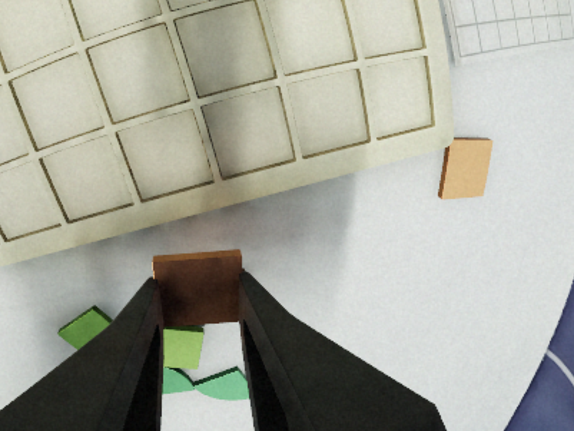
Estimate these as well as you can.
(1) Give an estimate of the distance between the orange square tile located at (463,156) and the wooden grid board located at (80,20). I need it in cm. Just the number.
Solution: 15.5
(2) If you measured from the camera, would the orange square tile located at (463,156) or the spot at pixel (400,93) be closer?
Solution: spot at pixel (400,93)
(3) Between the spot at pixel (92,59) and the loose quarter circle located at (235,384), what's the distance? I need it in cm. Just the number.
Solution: 16.2
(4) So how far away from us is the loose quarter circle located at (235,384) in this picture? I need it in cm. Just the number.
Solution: 18.2
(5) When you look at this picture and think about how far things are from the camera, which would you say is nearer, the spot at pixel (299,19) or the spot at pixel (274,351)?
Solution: spot at pixel (274,351)
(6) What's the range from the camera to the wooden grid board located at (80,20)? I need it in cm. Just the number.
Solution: 9.6
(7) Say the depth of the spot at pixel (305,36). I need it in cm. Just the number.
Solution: 11.7
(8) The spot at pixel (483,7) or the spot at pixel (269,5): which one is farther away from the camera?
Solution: spot at pixel (483,7)
